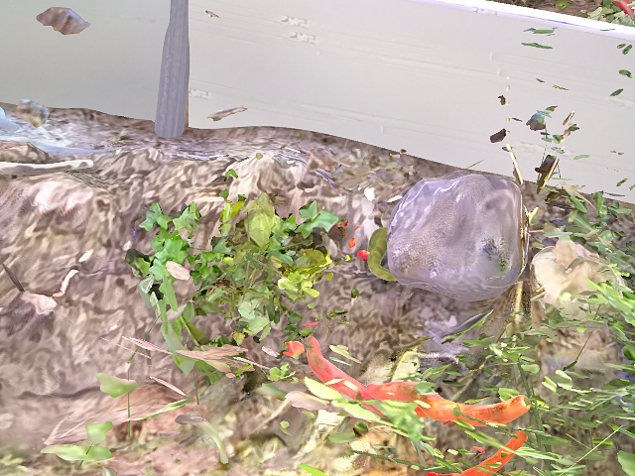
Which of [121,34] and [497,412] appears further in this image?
[121,34]

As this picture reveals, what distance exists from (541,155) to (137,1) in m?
0.44

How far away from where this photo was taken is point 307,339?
1663 millimetres

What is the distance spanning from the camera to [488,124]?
5.834 feet

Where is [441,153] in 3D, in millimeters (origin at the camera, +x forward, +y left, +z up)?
(1813, -127, 87)

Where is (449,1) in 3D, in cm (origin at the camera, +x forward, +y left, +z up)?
(170.4, -12.8, 22.9)

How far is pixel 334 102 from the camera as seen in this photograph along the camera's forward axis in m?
1.80

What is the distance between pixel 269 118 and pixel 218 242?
17.6 centimetres

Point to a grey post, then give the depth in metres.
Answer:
[176, 42], 1.799 metres

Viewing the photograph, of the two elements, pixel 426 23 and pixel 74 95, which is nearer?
pixel 426 23

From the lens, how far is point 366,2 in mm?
1724

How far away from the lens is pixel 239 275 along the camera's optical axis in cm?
170.1

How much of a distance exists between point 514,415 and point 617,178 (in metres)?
0.35

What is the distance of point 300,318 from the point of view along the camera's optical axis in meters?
1.67

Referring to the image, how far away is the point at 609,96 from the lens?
1.72 metres

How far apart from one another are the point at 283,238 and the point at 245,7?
24.2 cm

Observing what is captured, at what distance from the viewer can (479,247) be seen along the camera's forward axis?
164.1 cm
